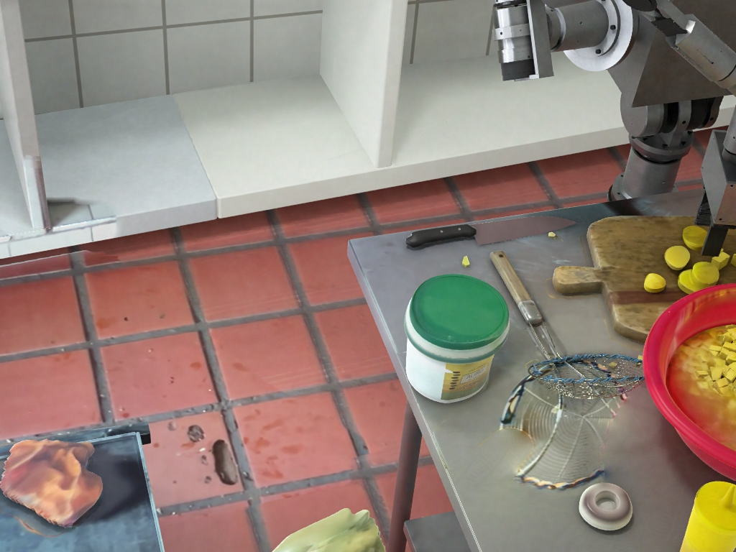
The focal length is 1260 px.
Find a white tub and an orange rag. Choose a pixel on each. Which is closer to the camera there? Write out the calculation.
White tub: at (458, 377), depth: about 185.9 cm
Orange rag: at (48, 474), depth: about 208.7 cm
Compare the depths: 185.9 < 208.7
Closer: white tub
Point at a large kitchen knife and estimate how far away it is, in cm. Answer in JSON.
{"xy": [504, 232], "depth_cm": 219.8}
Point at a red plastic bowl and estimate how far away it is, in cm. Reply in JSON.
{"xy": [706, 314], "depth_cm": 196.1}
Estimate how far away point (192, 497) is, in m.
2.82
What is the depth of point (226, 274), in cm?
335.7
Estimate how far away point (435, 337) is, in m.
1.81
